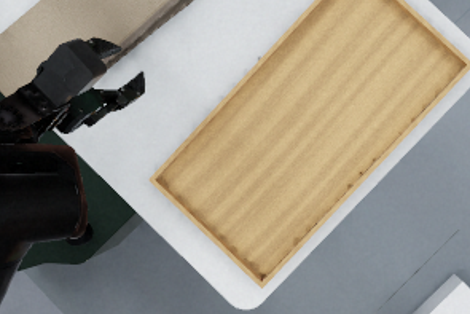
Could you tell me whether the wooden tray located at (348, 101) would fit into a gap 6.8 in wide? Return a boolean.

false

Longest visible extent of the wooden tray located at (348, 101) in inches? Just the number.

19.0

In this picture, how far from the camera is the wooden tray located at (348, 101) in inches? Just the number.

29.1

